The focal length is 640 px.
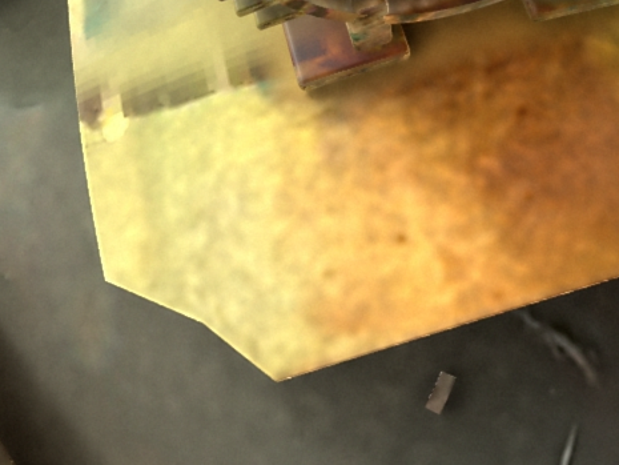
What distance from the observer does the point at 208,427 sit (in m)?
0.234

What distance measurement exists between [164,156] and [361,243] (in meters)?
0.070

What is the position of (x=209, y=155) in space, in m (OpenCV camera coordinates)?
(-0.031, -0.024, 0.200)

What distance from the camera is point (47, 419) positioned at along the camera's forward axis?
0.249m

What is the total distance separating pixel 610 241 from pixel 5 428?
0.249 metres

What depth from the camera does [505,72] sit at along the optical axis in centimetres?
18.6

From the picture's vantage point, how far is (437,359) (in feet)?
0.724

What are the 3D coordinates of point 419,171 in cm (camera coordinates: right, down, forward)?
(3.2, -1.8, 18.5)

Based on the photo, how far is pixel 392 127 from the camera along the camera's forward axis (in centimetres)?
18.9

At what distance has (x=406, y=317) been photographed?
6.96 inches

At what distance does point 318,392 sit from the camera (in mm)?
227

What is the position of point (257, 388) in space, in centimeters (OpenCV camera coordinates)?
(-2.0, 5.7, 23.2)

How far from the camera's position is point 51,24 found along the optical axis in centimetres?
29.0

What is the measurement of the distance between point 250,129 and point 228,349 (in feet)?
0.280

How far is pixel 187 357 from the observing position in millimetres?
241

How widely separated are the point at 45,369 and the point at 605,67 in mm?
239

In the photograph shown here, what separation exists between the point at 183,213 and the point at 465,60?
98 millimetres
